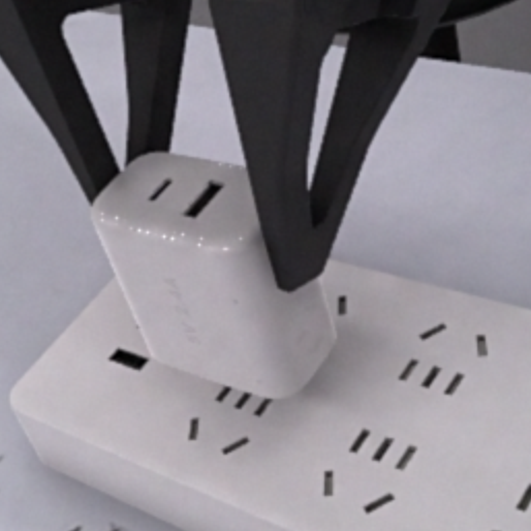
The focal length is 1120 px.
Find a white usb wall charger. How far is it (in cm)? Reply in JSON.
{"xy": [155, 248], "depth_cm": 25.4}
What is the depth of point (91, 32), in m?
0.537
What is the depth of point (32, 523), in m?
0.323
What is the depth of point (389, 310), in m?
0.305
